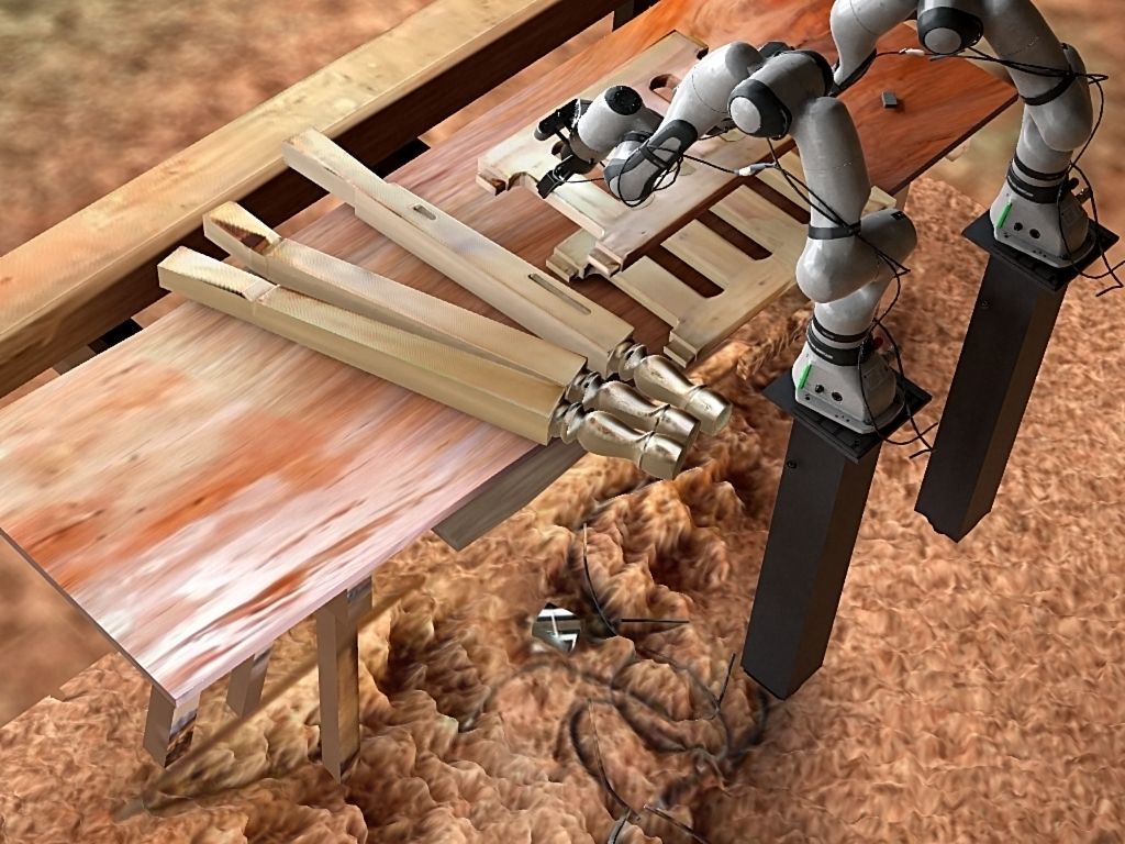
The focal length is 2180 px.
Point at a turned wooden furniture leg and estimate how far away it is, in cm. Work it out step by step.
Position in the image: (656, 452)
Endpoints: (163, 259), (681, 467)
Span in pixels = sqrt((681 - 163)^2 + (467 - 259)^2) = 558 px
Actual span ≈ 110.8 cm
Distance from the camera = focal length * actual span / span in pixels = 2180 * 110.8 / 558 = 432.9 cm
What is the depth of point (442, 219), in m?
4.380
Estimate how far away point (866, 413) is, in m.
4.129
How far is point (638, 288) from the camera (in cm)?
435.9
